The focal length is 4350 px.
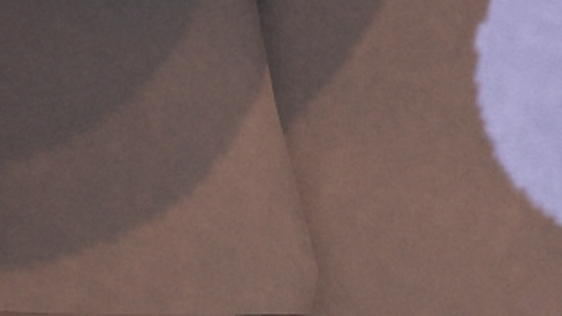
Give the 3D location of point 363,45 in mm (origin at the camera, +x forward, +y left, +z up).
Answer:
(620, -12, 16)

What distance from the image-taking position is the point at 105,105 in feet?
1.968

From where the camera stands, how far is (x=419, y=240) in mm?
612

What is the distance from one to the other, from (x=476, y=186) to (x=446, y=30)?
2.3 centimetres

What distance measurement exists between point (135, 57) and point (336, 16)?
3.3 cm

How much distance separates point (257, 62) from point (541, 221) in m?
0.047

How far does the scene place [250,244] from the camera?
0.605 meters

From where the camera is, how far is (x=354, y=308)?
61.0cm

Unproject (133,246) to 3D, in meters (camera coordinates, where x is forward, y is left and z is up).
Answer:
(0.593, 0.020, -0.012)

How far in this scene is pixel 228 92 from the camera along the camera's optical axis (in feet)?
2.012

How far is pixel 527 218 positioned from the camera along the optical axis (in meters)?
0.611

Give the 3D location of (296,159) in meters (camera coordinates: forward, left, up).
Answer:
(0.616, -0.002, 0.000)

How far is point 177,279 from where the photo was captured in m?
0.595

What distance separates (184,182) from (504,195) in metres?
0.046

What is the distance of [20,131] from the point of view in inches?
23.31

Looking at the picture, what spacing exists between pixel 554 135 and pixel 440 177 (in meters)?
0.017

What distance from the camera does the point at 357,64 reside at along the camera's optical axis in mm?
619
